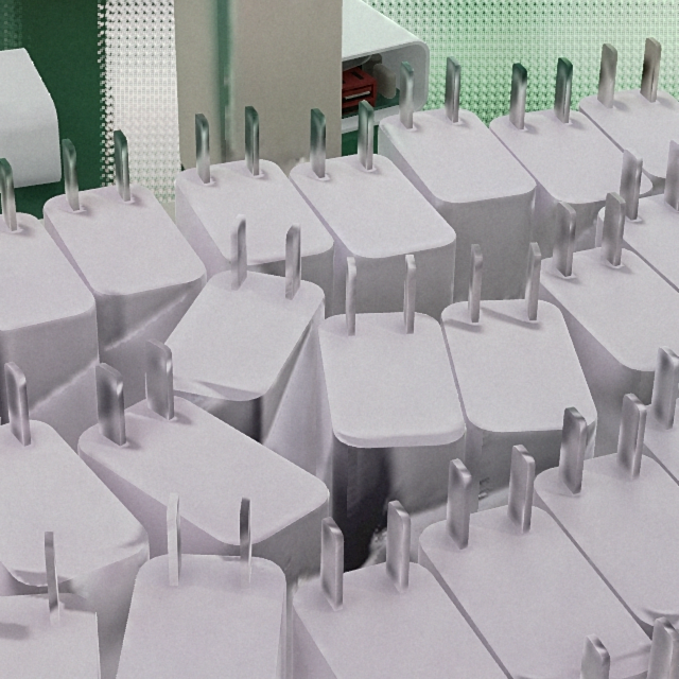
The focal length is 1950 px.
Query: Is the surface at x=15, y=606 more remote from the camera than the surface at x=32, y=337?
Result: no
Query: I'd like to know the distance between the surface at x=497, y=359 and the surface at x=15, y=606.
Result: 12 cm
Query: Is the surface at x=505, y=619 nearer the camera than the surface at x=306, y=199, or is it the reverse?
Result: the surface at x=505, y=619
